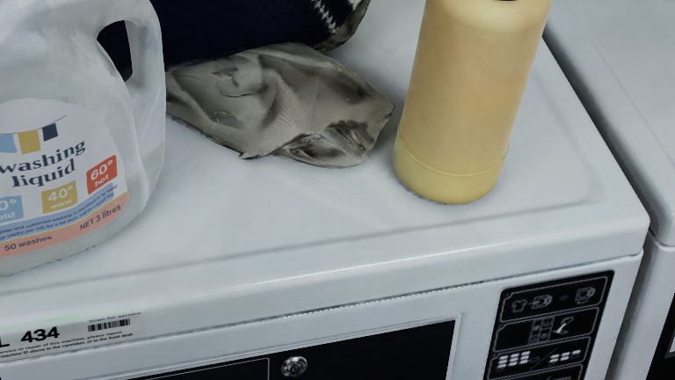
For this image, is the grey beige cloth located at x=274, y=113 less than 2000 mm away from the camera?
Yes

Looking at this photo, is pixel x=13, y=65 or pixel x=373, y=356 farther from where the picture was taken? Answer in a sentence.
In this photo, of pixel x=13, y=65 and pixel x=373, y=356, the more distant one is pixel x=373, y=356.

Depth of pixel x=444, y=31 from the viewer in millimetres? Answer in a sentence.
Pixel x=444, y=31 sits 808 mm from the camera.

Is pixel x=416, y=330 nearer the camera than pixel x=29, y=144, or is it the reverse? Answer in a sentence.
From the camera's viewpoint, the closer of pixel x=416, y=330 and pixel x=29, y=144 is pixel x=29, y=144.

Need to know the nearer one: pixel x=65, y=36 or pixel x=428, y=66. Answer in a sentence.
The nearer to the camera, of pixel x=65, y=36 and pixel x=428, y=66, is pixel x=65, y=36.

